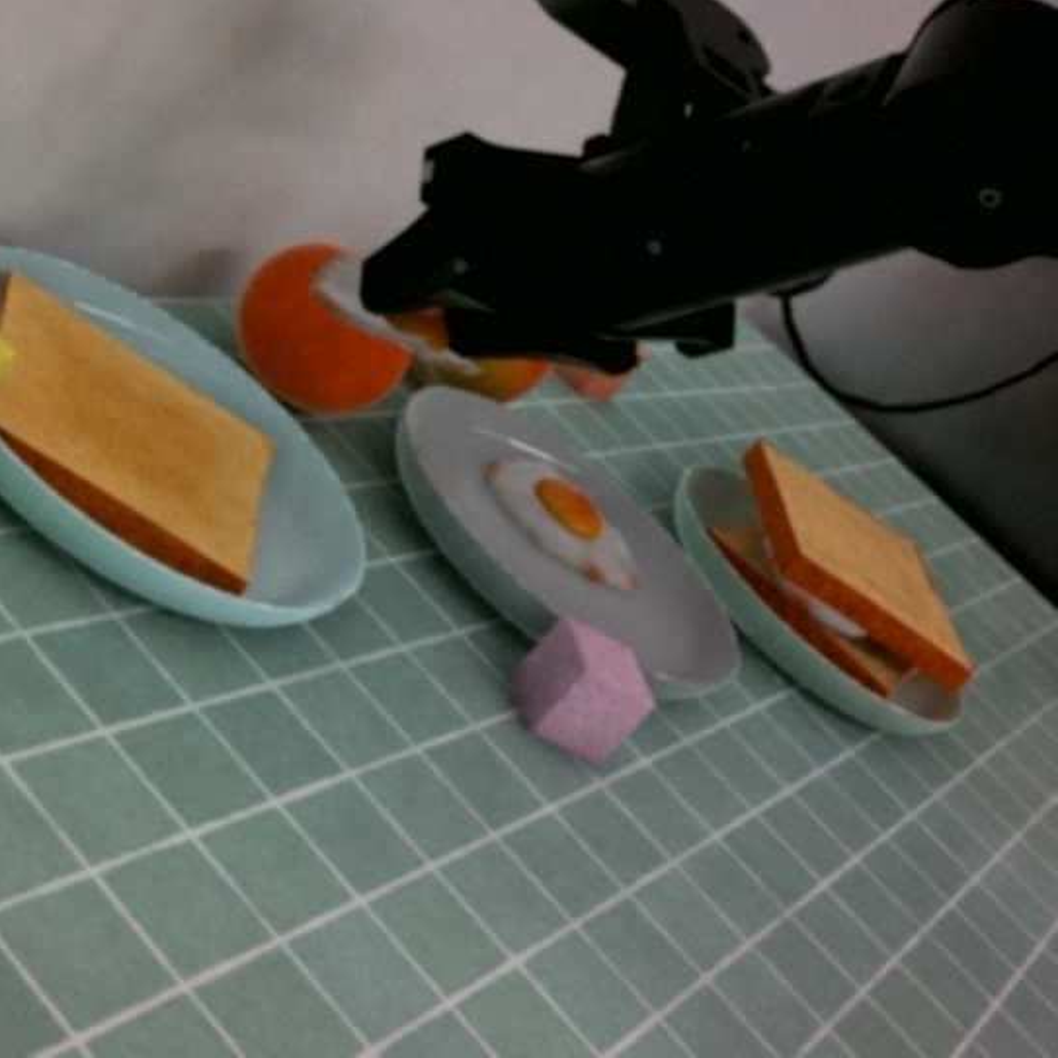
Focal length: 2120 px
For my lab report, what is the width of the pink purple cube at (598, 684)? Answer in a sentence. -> Side to side, the width of the pink purple cube at (598, 684) is about 48 mm.
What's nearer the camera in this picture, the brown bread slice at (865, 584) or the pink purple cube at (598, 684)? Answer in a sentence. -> Of the brown bread slice at (865, 584) and the pink purple cube at (598, 684), the lower depth value goes to the pink purple cube.
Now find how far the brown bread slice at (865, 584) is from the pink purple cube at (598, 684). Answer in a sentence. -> Taking depth into account, the pink purple cube at (598, 684) and the brown bread slice at (865, 584) are 292 mm apart.
